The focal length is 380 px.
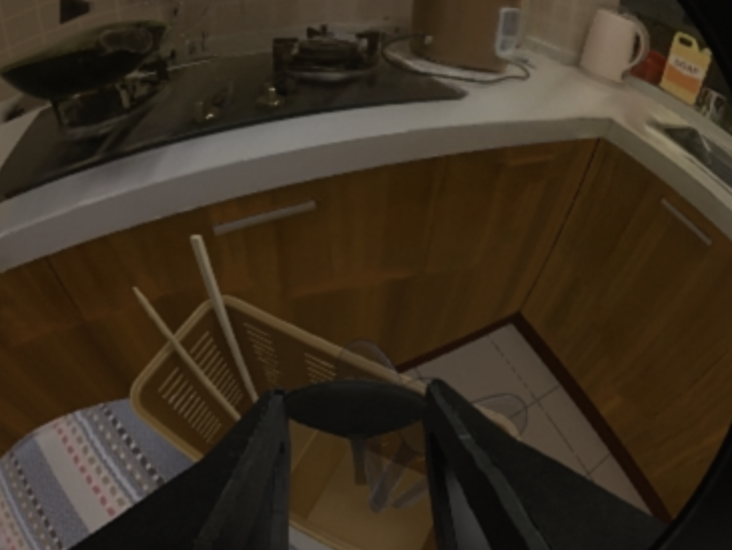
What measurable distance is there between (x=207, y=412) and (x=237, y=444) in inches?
8.74

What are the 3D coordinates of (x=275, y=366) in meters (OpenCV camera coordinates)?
(-0.063, 0.064, 0.259)

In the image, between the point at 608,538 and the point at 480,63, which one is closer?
the point at 608,538

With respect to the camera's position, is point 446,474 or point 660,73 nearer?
point 446,474

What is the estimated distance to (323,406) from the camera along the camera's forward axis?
107mm

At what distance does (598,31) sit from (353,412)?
1.327 m

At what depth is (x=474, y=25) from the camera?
69.7cm

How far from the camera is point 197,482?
0.051 m

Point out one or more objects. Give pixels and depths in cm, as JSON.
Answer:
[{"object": "yellow soap jug", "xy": [686, 87], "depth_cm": 87.5}, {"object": "slow cooker", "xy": [470, 35], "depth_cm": 71.6}, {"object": "wok", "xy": [61, 63], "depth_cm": 36.0}, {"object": "white kettle", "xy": [618, 29], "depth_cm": 81.9}]

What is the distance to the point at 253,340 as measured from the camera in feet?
0.815

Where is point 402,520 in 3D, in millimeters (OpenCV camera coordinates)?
(31, 195, 261)

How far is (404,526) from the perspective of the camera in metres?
0.258

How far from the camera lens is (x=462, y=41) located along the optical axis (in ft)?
2.400

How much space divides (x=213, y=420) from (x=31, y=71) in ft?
1.789

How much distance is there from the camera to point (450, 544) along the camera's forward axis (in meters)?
0.071

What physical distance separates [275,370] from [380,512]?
0.470 ft

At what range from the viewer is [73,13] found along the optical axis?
39.1cm

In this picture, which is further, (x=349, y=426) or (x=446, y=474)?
(x=349, y=426)
